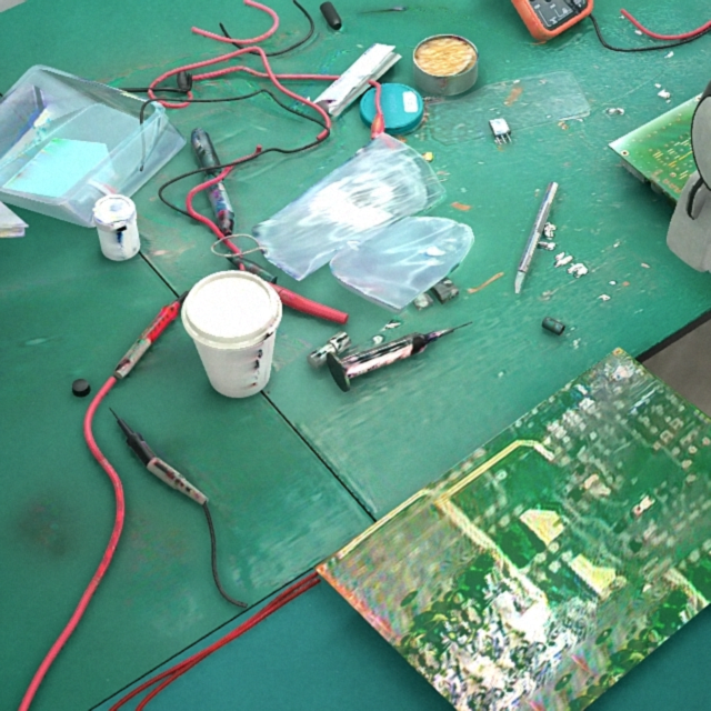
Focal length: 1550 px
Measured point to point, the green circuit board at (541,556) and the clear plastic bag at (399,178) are 0.44 m apart.
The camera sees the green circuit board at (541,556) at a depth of 1.18 m.
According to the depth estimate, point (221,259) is 1.42 m from the camera.
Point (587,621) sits 1.15 m from the camera.
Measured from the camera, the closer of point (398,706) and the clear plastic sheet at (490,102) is point (398,706).
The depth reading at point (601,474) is 1.23 m.
